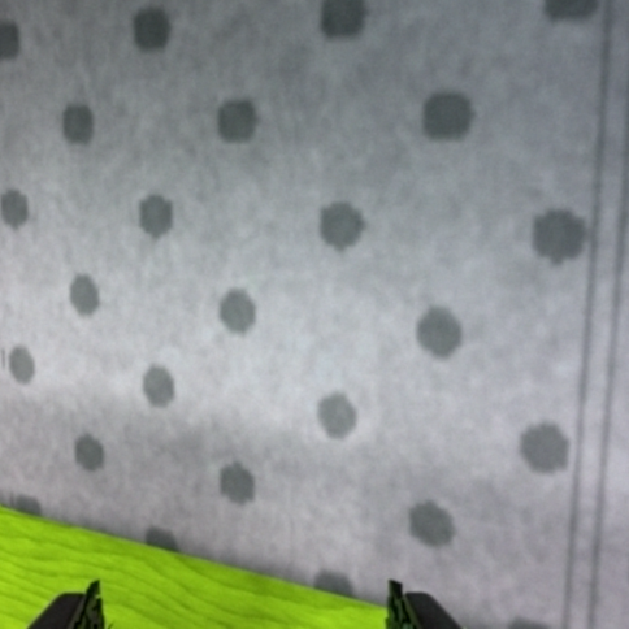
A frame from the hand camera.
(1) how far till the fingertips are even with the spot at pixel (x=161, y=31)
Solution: approx. 7.9 cm
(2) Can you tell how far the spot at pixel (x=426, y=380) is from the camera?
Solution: approx. 13.3 cm
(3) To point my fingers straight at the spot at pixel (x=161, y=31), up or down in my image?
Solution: up
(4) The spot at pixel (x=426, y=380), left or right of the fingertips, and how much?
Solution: 3.3 cm right
